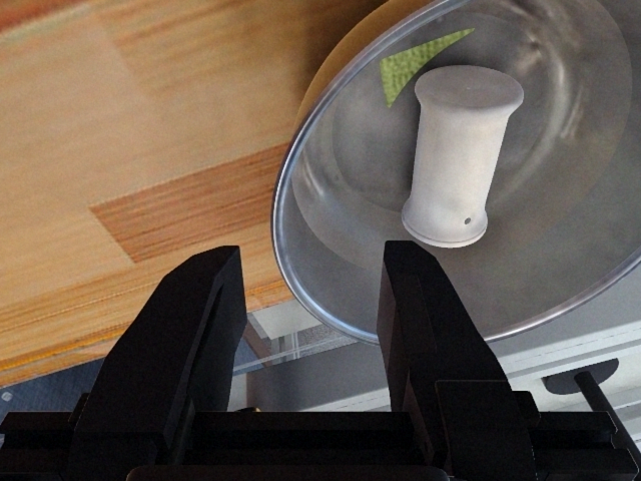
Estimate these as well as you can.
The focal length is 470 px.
the green cloth at pixel (398,68) depth (from camera): 0.145 meters
the spot at pixel (183,409) → the white salt shaker at pixel (456,160) length: 0.101 meters
distance from camera to the white salt shaker at pixel (456,160): 0.137 meters
camera range to the spot at pixel (608,157): 0.155 meters
depth of the spot at pixel (521,326): 0.163 meters
viewer distance to the spot at pixel (486,449): 0.065 meters
